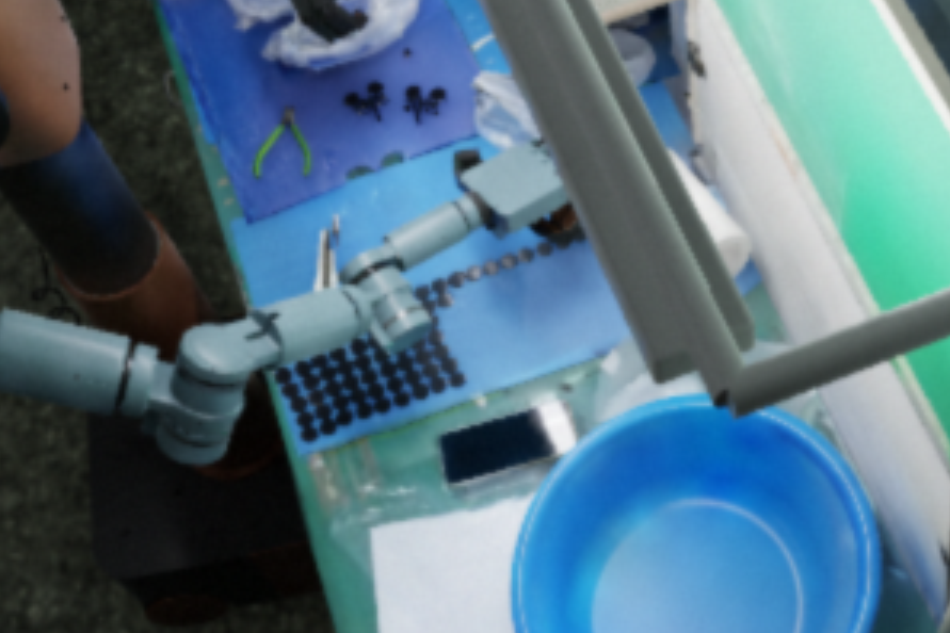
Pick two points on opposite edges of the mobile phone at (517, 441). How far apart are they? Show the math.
True size ≈ 16.6 cm
Opposite edges: (442, 463), (575, 425)
Apparent size = sqrt((575 - 442)^2 + (463 - 425)^2) = 138 px
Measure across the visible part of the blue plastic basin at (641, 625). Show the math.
True size ≈ 38.0 cm
Opposite edges: (515, 547), (876, 616)
Apparent size = sqrt((876 - 515)^2 + (616 - 547)^2) = 368 px
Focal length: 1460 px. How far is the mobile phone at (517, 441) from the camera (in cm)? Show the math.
Depth = focal length * true size / apparent size = 1460 * 16.6 / 138 = 175.6 cm
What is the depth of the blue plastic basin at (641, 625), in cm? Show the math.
Depth = focal length * true size / apparent size = 1460 * 38.0 / 368 = 150.8 cm
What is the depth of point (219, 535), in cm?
246.0
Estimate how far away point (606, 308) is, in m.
1.834
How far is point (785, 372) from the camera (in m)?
0.859
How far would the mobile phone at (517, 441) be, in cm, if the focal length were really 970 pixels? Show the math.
Depth = focal length * true size / apparent size = 970 * 16.6 / 138 = 116.7 cm
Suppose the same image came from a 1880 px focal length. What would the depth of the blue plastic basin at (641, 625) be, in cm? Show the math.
Depth = focal length * true size / apparent size = 1880 * 38.0 / 368 = 194.1 cm
